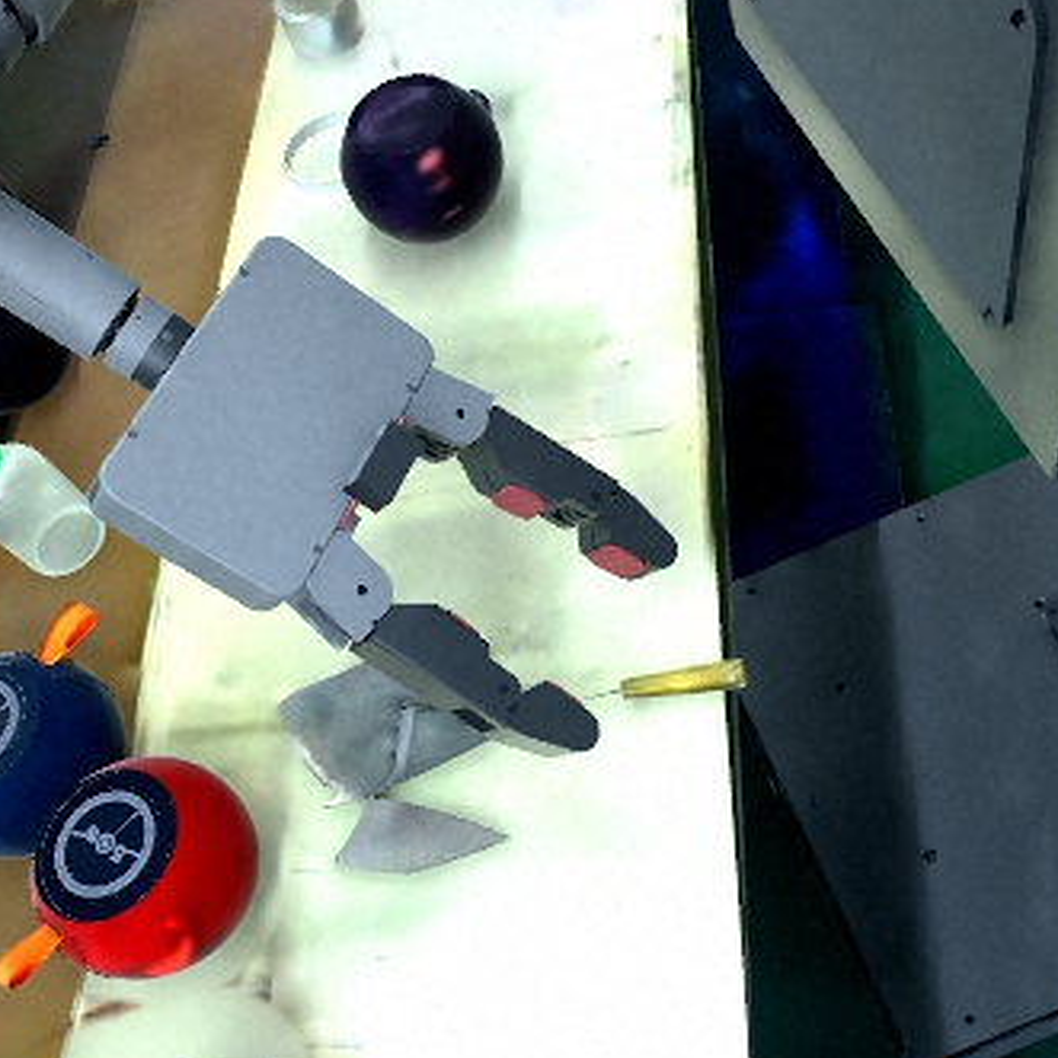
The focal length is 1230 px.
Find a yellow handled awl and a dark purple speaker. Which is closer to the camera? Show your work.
Yellow handled awl: pixel (685, 679), depth ≈ 77.0 cm
Dark purple speaker: pixel (439, 142), depth ≈ 94.3 cm
Compare the depths: 77.0 < 94.3
Closer: yellow handled awl
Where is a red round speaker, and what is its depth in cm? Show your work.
Location: (100, 896)
Endpoints: (104, 977), (185, 761)
Span in the image = sqrt((185 - 104)^2 + (977 - 761)^2) = 231 px
True span ≈ 12.9 cm
Distance from the camera = focal length * true span / span in the image = 1230 * 12.9 / 231 = 68.7 cm
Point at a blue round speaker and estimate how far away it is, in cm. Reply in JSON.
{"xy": [14, 739], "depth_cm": 74.5}
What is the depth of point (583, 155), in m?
1.038
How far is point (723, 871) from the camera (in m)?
0.726
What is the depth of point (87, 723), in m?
0.772
